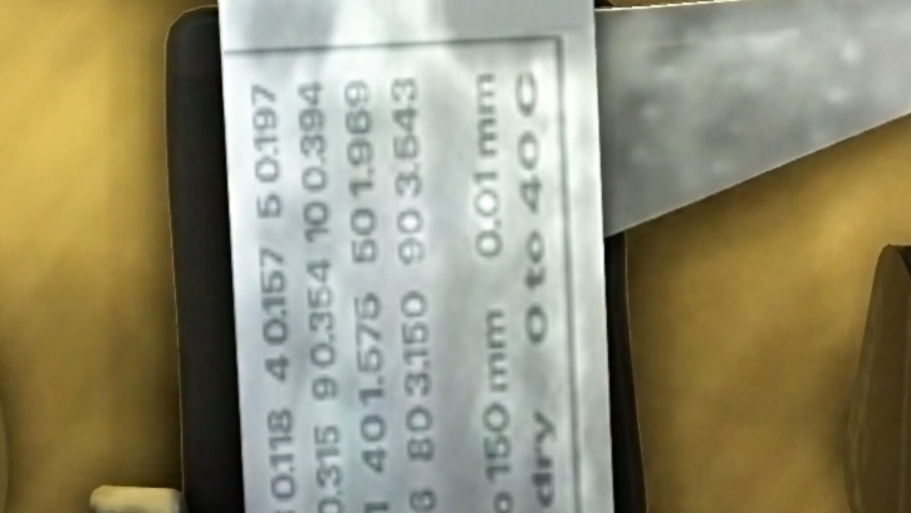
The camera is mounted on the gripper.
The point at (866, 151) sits 4.3 in from the camera.
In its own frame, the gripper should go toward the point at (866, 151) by 1.3 in to the right and 0.4 in up.
